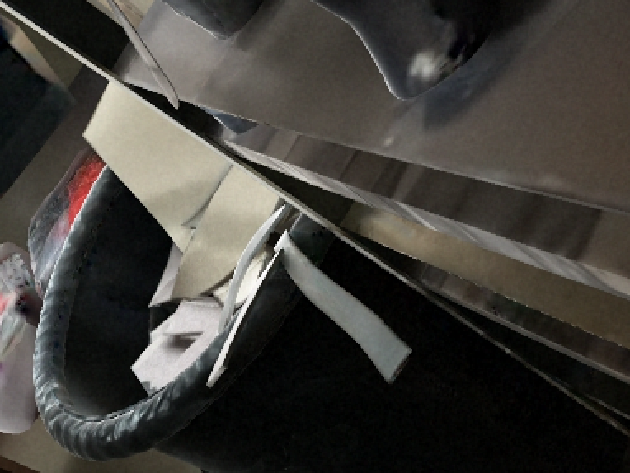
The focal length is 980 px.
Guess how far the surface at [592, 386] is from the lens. 37.3 inches
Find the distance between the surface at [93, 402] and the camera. 42.8 inches
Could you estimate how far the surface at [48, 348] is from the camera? 44.0 inches
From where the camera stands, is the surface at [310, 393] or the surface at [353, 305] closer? the surface at [353, 305]
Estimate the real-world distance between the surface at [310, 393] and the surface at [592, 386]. 10.8 inches
